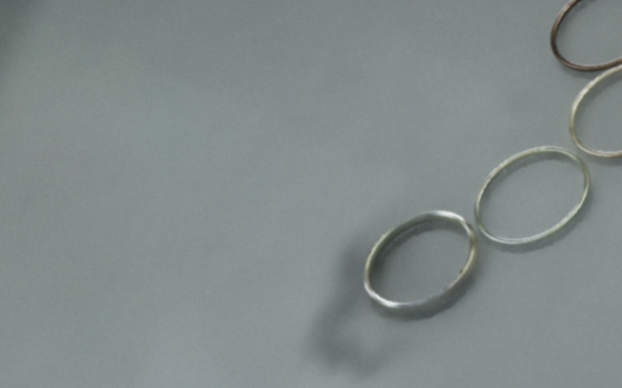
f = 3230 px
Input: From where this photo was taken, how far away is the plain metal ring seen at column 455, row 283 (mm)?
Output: 510 mm
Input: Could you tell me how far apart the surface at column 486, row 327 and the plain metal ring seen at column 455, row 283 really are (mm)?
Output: 10 mm
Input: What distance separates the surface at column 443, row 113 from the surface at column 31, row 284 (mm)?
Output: 78 mm
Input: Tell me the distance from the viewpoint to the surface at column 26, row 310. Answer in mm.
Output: 553 mm
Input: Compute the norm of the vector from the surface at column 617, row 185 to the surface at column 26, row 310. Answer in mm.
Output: 108 mm
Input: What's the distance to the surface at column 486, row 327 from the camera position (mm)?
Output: 504 mm
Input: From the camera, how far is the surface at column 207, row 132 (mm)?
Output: 562 mm
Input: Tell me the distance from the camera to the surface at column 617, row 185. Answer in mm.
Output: 512 mm
